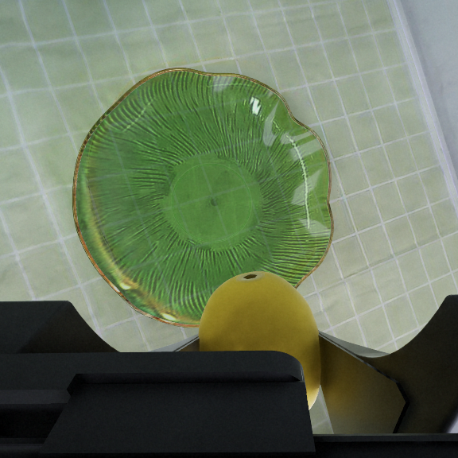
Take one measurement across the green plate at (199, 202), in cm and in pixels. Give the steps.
True size ~ 23.5 cm
Edge pixels: (79, 237), (322, 142)
Size in the image = sqrt((322 - 79)**2 + (237 - 142)**2) = 261 px
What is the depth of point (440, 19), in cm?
30.5
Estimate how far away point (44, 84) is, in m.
0.253
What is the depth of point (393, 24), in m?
0.337
